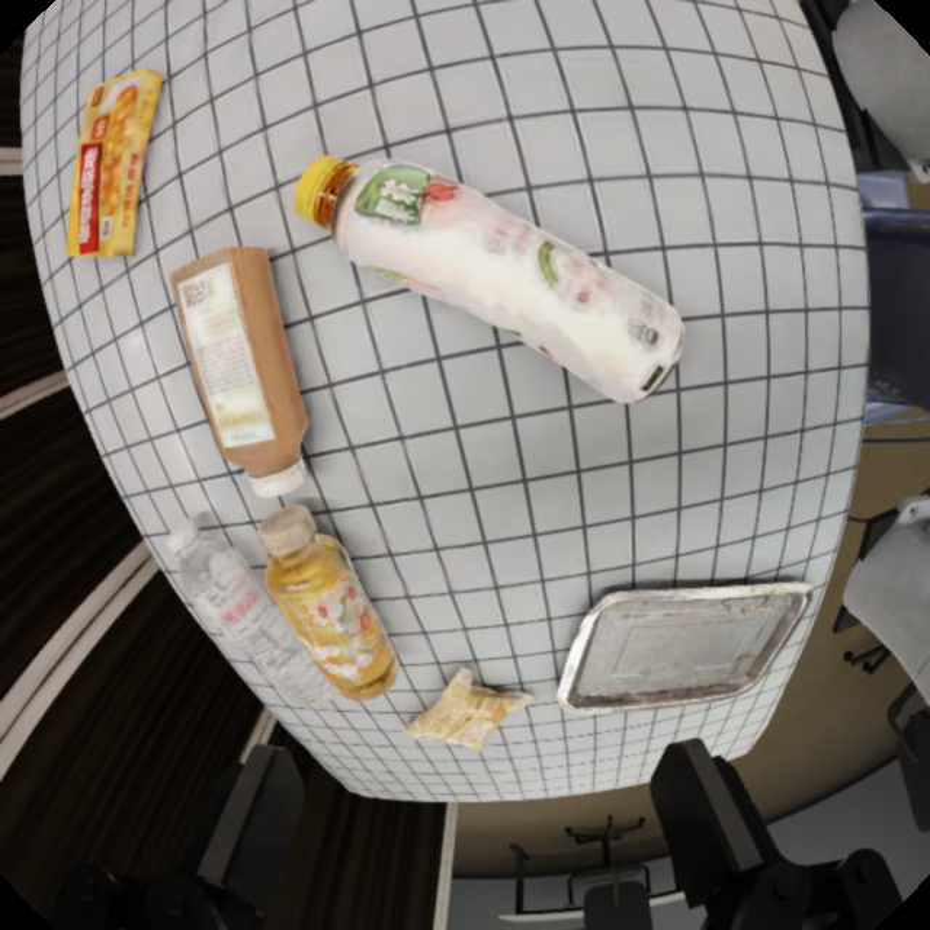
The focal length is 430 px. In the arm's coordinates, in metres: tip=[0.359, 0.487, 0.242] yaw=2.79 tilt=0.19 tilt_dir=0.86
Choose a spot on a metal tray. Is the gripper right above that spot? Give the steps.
Metal tray: at (645, 627)
Spot straight below the gripper: (492, 423)
Error right in the image: about 0.148 m
Error up in the image: about -0.190 m
Image right, in the arm's axes = (cos(yaw), sin(yaw)) = (cos(2.79), sin(2.79)) = (-0.939, 0.344)
Image up, in the arm's axes = (-sin(yaw), cos(yaw)) = (-0.344, -0.939)
Move = error right * image right + error up * image up = 0.148 * (-0.939, 0.344) + (-0.190) * (-0.344, -0.939) = (-0.074, 0.229) m
Goal = tip + move = (0.359, 0.487) + (-0.074, 0.229) = (0.285, 0.716) m
Length of the move = sqrt((-0.074)^2 + 0.229^2) = 0.241 m
Lined up (within 0.02 m)? 0.241 >= 0.02, so no
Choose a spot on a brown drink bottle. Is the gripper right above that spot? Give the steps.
Brown drink bottle: at (247, 384)
Spot straight below the gripper: (492, 423)
Error right in the image: about -0.141 m
Error up in the image: about 0.043 m
Image right, in the arm's axes = (cos(yaw), sin(yaw)) = (cos(2.79), sin(2.79)) = (-0.939, 0.344)
Image up, in the arm's axes = (-sin(yaw), cos(yaw)) = (-0.344, -0.939)
Move = error right * image right + error up * image up = -0.141 * (-0.939, 0.344) + 0.043 * (-0.344, -0.939) = (0.118, -0.089) m
Goal = tip + move = (0.359, 0.487) + (0.118, -0.089) = (0.477, 0.398) m
Length of the move = sqrt(0.118^2 + (-0.089)^2) = 0.148 m
Lined up (within 0.02 m)? 0.148 >= 0.02, so no
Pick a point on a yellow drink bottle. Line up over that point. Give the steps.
Yellow drink bottle: at (355, 631)
Spot straight below the gripper: (492, 423)
Error right in the image: about -0.099 m
Error up in the image: about -0.148 m
Image right, in the arm's axes = (cos(yaw), sin(yaw)) = (cos(2.79), sin(2.79)) = (-0.939, 0.344)
Image up, in the arm's axes = (-sin(yaw), cos(yaw)) = (-0.344, -0.939)
Move = error right * image right + error up * image up = -0.099 * (-0.939, 0.344) + (-0.148) * (-0.344, -0.939) = (0.144, 0.105) m
Goal = tip + move = (0.359, 0.487) + (0.144, 0.105) = (0.503, 0.592) m
Length of the move = sqrt(0.144^2 + 0.105^2) = 0.178 m
Lined up before the move (within 0.02 m)? 0.178 >= 0.02, so no
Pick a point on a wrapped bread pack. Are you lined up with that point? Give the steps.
Wrapped bread pack: at (458, 708)
Spot straight below the gripper: (492, 423)
Error right in the image: about -0.023 m
Error up in the image: about -0.283 m
Image right, in the arm's axes = (cos(yaw), sin(yaw)) = (cos(2.79), sin(2.79)) = (-0.939, 0.344)
Image up, in the arm's axes = (-sin(yaw), cos(yaw)) = (-0.344, -0.939)
Move = error right * image right + error up * image up = -0.023 * (-0.939, 0.344) + (-0.283) * (-0.344, -0.939) = (0.119, 0.258) m
Goal = tip + move = (0.359, 0.487) + (0.119, 0.258) = (0.478, 0.745) m
Length of the move = sqrt(0.119^2 + 0.258^2) = 0.284 m
Lined up (within 0.02 m)? 0.284 >= 0.02, so no
